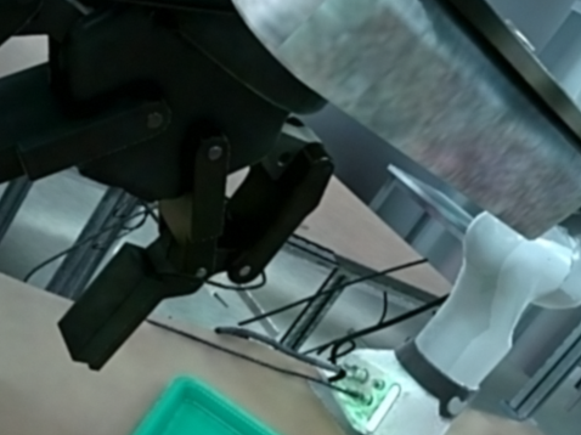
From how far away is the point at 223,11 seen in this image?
17.9 cm

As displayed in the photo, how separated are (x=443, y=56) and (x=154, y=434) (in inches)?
27.86

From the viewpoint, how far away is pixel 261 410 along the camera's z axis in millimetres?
1020

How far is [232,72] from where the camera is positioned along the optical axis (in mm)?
203

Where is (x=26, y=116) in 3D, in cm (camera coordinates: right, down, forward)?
(-7.2, -2.8, 21.3)

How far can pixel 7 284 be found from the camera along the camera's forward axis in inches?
35.51

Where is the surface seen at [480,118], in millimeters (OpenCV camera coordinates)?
(38, -20, 164)

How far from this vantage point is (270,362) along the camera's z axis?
1.173 m

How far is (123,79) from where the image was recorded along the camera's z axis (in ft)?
0.700

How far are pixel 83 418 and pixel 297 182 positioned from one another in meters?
0.572

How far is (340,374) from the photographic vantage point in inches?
46.67

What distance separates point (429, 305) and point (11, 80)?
111.3cm

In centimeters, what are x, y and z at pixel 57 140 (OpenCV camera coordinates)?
(-6.2, -2.0, 20.7)

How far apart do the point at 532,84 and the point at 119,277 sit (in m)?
0.167

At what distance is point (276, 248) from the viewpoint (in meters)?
0.291

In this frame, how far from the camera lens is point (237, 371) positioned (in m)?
1.078
